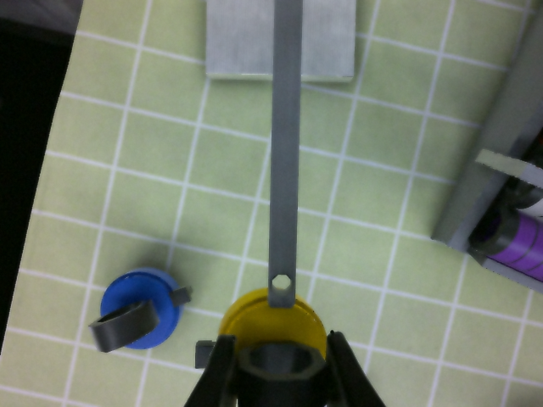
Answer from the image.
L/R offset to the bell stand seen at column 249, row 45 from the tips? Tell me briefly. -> Around 1.7 cm left.
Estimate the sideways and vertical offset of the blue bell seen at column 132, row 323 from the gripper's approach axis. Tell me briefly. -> The gripper should go 7.2 cm left and 2.8 cm down.
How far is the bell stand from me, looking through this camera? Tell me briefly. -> Looks like 21.7 cm.
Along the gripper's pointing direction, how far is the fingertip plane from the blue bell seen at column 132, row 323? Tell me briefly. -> Close to 3.8 cm.
